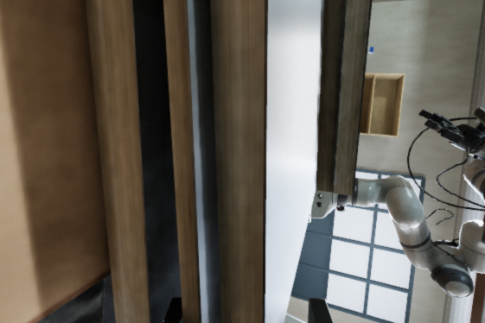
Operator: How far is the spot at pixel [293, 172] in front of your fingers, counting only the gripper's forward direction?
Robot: 0.6 inches
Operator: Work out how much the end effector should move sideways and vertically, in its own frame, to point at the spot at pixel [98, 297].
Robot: 3.7 inches left and 1.1 inches down
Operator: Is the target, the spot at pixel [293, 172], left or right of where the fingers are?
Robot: Right
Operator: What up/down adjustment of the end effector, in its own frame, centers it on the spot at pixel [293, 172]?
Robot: 2.4 inches up
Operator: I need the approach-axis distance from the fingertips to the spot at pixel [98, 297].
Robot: 1.4 inches
